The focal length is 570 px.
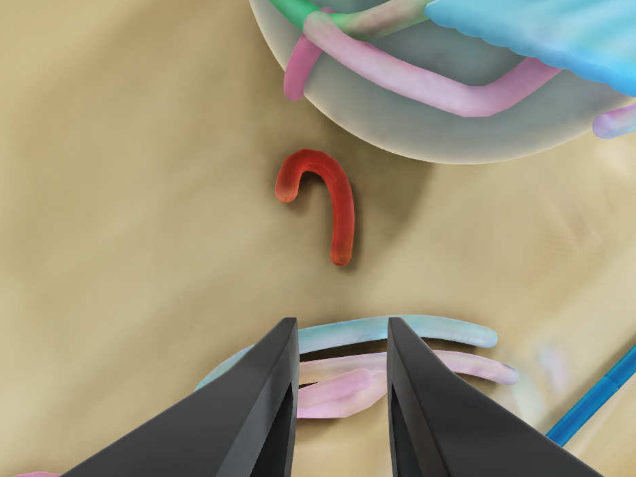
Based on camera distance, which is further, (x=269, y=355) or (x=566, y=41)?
(x=269, y=355)

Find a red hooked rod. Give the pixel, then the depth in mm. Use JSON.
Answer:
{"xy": [285, 189], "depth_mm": 158}

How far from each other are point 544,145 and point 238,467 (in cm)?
8.3

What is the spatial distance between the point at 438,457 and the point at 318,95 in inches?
2.95

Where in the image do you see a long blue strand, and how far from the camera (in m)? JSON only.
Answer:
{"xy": [559, 438], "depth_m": 0.175}

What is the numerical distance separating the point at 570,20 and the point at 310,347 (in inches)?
4.36

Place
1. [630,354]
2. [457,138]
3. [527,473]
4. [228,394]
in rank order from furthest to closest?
[630,354] > [457,138] > [228,394] > [527,473]

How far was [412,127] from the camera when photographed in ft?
0.35

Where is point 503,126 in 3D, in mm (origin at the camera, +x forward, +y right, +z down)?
(101, 33, -20)

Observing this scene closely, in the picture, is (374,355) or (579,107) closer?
(579,107)

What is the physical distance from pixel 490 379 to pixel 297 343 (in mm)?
83

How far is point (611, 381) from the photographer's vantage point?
0.602ft

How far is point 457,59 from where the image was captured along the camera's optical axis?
0.295ft

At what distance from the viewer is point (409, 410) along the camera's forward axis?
87 mm

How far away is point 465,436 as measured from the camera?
0.07m

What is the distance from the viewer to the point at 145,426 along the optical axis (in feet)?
0.24

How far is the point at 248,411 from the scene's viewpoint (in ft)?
0.25

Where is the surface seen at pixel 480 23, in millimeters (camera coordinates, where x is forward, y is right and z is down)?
(72, 21, -27)

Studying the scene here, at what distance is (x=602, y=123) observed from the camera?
0.10 metres
